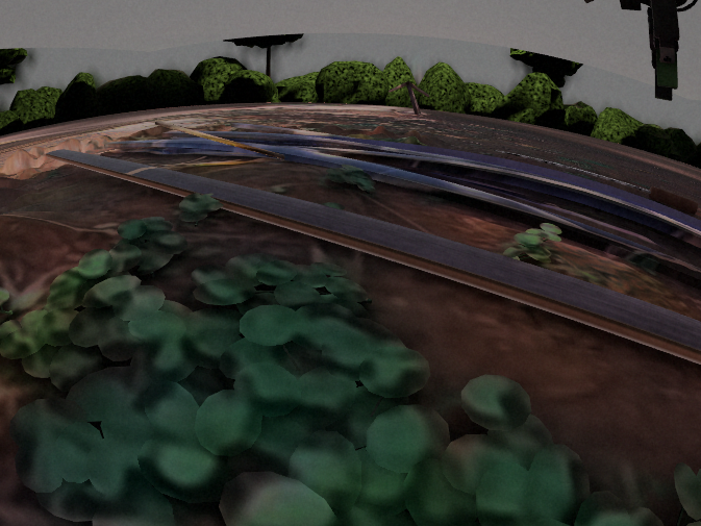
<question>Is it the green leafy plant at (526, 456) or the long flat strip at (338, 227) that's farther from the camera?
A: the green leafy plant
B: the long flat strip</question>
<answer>B</answer>
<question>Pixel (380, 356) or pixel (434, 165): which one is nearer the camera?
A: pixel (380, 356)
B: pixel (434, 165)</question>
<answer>A</answer>
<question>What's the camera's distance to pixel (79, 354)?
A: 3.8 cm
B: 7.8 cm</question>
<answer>B</answer>
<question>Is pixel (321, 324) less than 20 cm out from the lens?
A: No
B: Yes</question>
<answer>B</answer>
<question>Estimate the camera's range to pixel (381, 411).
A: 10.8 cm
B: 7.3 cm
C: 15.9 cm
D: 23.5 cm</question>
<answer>B</answer>
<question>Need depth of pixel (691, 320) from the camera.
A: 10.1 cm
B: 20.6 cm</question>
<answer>A</answer>
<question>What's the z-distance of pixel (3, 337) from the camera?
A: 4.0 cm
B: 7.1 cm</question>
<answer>B</answer>
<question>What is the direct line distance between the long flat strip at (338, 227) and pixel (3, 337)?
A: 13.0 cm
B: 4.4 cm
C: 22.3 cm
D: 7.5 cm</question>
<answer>A</answer>
